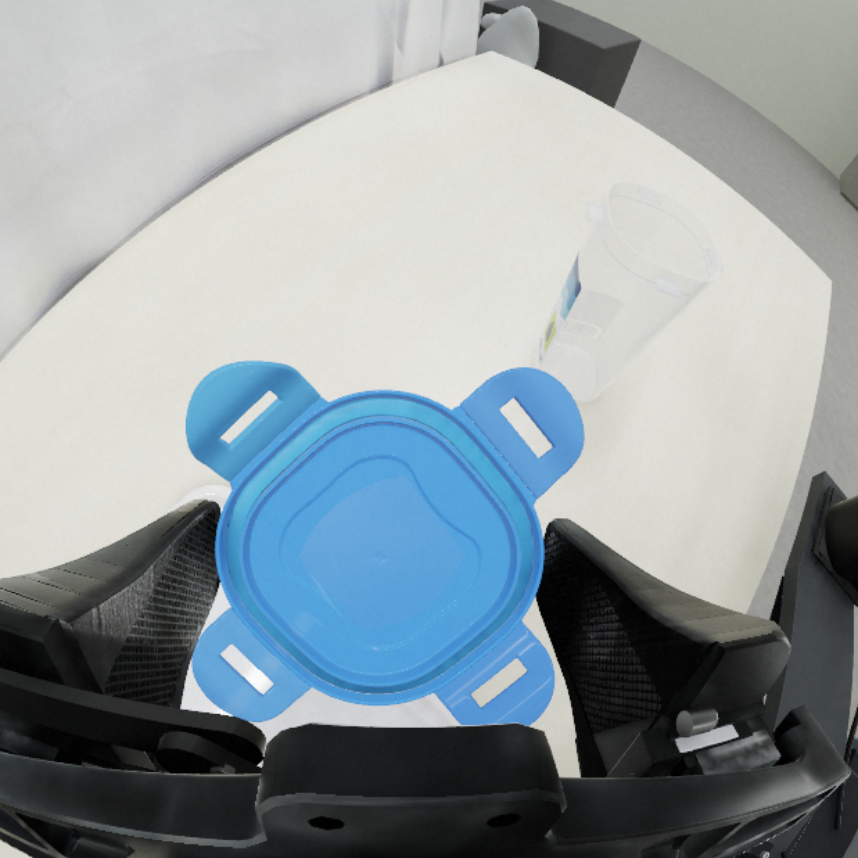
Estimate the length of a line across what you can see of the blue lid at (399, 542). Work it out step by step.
Real size ≈ 8.9 cm
Opposite edges: (216, 540), (543, 545)
Size in pixels = sqrt((543 - 216)^2 + (545 - 540)^2) = 327 px
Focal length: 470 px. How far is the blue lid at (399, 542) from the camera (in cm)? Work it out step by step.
Depth = focal length * real size / size in pixels = 470 * 8.9 / 327 = 12.8 cm
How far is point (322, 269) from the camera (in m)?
0.387
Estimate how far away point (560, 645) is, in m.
0.105
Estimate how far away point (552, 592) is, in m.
0.114
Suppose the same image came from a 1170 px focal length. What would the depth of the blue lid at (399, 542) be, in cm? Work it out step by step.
Depth = focal length * real size / size in pixels = 1170 * 8.9 / 327 = 31.8 cm
